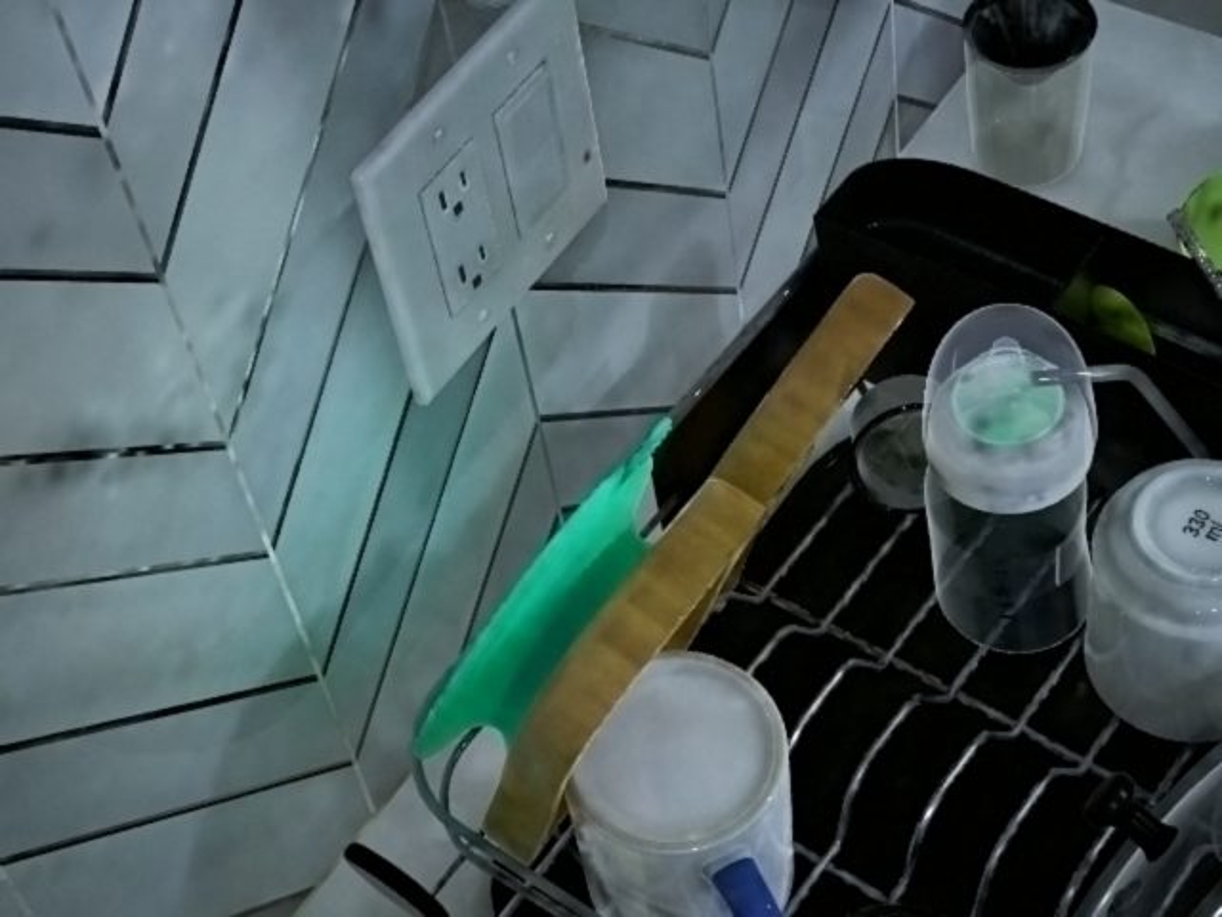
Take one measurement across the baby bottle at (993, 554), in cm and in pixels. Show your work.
Real size ≈ 6.4 cm
Edge pixels: (931, 554), (1090, 554)
Size in pixels = 1090 - 931 = 159 px
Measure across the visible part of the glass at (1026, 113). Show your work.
Real size ≈ 5.7 cm
Edge pixels: (969, 113), (1086, 113)
Size in pixels = 1086 - 969 = 117 px
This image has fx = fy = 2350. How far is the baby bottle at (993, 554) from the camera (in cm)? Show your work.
Distance from the camera = focal length * real size / size in pixels = 2350 * 6.4 / 159 = 94.6 cm
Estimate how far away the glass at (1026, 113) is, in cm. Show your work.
Distance from the camera = focal length * real size / size in pixels = 2350 * 5.7 / 117 = 114.5 cm
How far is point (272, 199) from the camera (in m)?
0.788
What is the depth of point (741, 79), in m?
1.044
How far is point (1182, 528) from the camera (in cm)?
88.0
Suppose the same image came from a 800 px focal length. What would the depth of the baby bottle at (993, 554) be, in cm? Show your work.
Distance from the camera = focal length * real size / size in pixels = 800 * 6.4 / 159 = 32.2 cm
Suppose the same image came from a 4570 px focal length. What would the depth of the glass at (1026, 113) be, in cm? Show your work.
Distance from the camera = focal length * real size / size in pixels = 4570 * 5.7 / 117 = 222.6 cm
